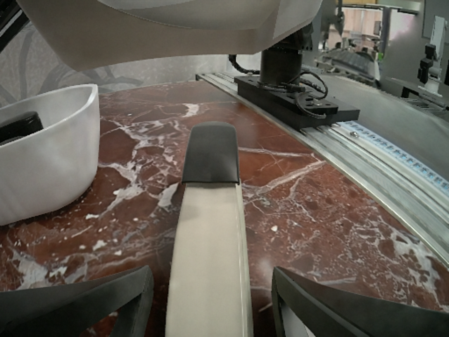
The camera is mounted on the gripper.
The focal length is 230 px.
In the end effector's frame, what displacement reaches pixel [434, 171] in inches?
10.2 in right, 1.3 in up and 4.0 in forward to reach pixel [434, 171].

Estimate the straight-line distance from the gripper tips to pixel [144, 170]. Give it in inches.
Distance is 4.8 in.

How long is a straight line from the fingertips to pixel [160, 208] in inches?
2.8 in from the fingertips.

